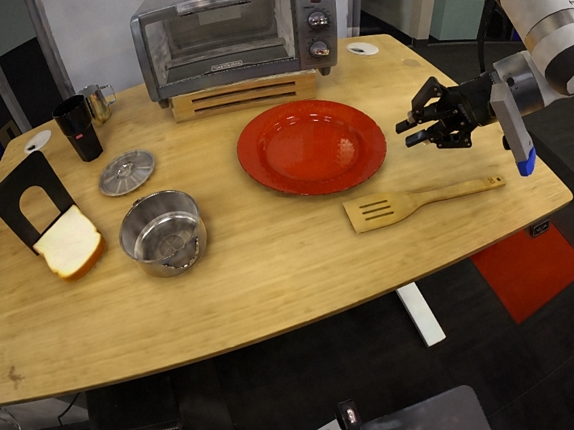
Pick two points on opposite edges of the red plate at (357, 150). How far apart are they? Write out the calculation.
True size ≈ 25.4 cm
Opposite edges: (236, 147), (386, 147)
Size in the image = 386 − 236 = 150 px
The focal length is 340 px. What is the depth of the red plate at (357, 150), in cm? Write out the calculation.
Distance from the camera = focal length × true size ÷ size in the image = 340 × 25.4 ÷ 150 = 57.6 cm
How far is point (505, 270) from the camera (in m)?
1.325
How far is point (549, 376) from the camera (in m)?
1.018
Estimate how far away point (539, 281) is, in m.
1.281
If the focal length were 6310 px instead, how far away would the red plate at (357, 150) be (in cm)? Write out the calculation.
Distance from the camera = focal length × true size ÷ size in the image = 6310 × 25.4 ÷ 150 = 1068.5 cm
